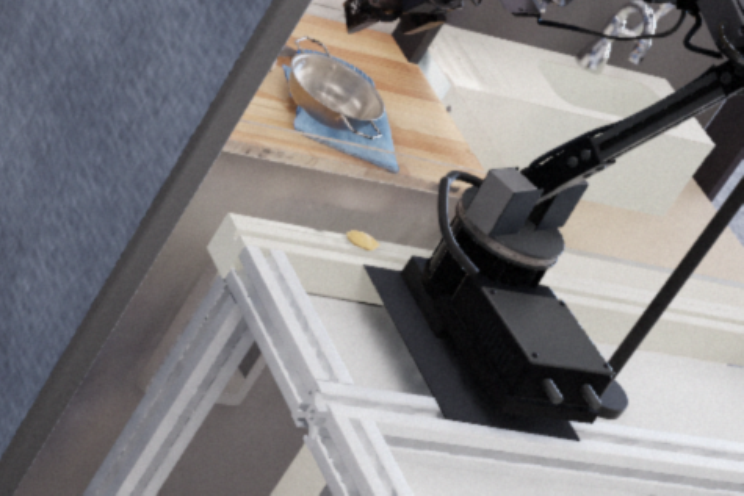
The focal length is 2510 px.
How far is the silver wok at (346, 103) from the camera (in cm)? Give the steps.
True size ≈ 11.1 cm
Endpoints: (291, 59), (382, 133)
Size in the image = √((382 - 291)² + (133 - 59)²) = 117 px
Distance from the camera = focal length × true size / size in the image = 2510 × 11.1 / 117 = 238.1 cm
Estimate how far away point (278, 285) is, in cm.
204.9
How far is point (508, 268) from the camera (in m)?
2.075
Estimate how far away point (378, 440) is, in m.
1.931
